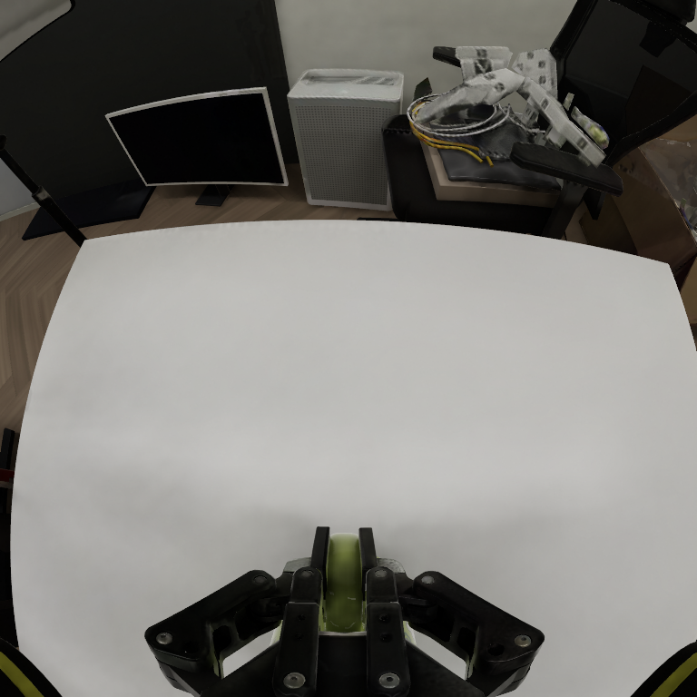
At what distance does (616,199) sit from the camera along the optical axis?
934 millimetres

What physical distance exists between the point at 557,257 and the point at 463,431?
222 millimetres

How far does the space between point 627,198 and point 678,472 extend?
1.133 m

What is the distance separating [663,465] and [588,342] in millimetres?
155

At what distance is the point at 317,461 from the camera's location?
0.258m

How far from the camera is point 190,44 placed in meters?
0.846

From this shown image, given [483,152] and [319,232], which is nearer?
[319,232]

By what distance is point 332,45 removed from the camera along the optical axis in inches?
35.71

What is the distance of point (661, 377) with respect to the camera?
0.864 ft

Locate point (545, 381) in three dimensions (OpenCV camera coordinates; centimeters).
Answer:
(17.4, 2.9, 27.2)

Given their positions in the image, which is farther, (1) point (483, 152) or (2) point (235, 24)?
(2) point (235, 24)

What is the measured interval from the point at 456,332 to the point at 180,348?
25.2 centimetres

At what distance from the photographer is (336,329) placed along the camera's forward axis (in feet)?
0.980

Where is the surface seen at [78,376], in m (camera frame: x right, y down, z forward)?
(-0.290, 0.030, 0.294)

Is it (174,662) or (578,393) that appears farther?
(578,393)

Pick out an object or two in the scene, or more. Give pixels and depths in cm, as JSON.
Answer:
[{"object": "screen", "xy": [227, 157], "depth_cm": 109.1}, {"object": "flat carton", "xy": [480, 189], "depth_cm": 66.5}]

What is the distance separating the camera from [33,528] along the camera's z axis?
0.229m

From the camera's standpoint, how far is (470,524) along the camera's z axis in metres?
0.233
